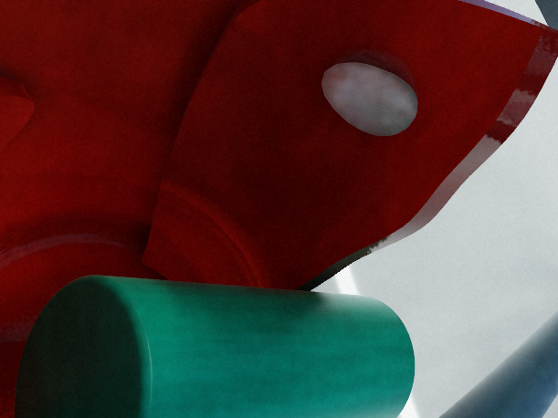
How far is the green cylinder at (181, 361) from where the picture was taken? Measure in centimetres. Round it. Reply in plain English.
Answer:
About 7 cm.
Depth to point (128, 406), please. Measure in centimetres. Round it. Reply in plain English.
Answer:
Looks like 7 cm.
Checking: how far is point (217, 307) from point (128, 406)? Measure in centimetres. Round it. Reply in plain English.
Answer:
About 2 cm apart.
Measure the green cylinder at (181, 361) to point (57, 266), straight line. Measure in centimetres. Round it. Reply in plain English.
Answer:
Approximately 9 cm.
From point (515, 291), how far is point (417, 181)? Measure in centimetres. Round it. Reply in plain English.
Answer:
About 15 cm, straight-line.
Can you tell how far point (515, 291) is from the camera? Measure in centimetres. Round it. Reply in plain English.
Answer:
About 21 cm.
